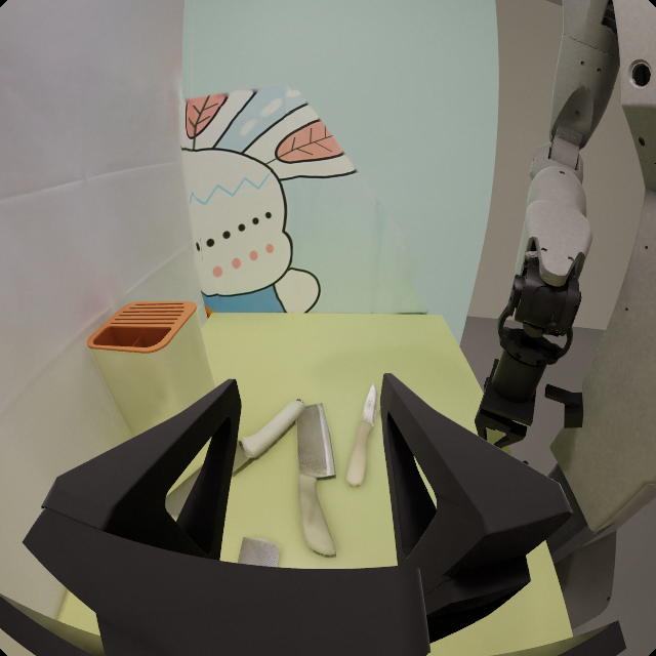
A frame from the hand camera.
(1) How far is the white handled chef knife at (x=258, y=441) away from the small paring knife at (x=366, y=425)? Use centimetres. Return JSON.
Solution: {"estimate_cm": 17.0}
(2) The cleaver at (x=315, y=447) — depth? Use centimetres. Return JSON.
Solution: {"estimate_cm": 45.3}
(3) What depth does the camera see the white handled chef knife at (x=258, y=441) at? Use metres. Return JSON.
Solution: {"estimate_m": 0.442}
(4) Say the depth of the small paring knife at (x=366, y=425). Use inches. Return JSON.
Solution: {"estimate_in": 19.0}
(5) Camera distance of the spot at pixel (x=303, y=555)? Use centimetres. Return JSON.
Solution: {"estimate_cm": 31.2}
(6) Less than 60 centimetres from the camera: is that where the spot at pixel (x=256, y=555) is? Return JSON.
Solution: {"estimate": true}
